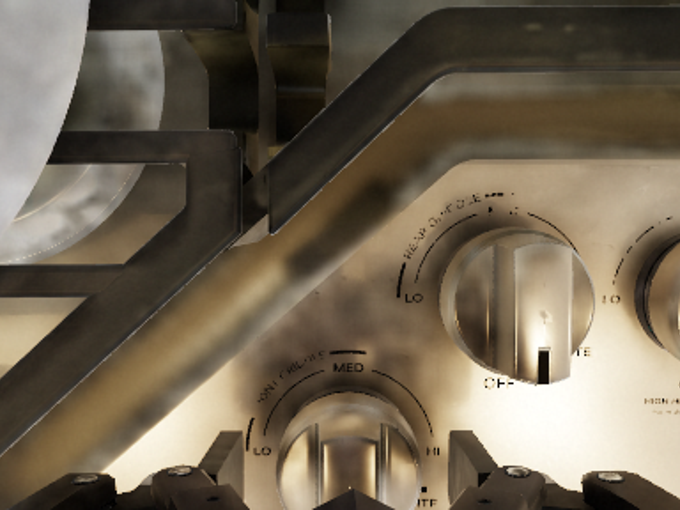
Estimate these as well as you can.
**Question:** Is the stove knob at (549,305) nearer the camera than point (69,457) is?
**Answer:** Yes.

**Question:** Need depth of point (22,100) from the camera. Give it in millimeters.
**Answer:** 129 mm.

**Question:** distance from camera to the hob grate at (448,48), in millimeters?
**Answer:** 169 mm.

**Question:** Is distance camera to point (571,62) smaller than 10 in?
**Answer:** Yes.

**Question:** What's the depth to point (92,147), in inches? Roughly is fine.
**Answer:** 7 in.

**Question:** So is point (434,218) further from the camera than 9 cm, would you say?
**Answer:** Yes.

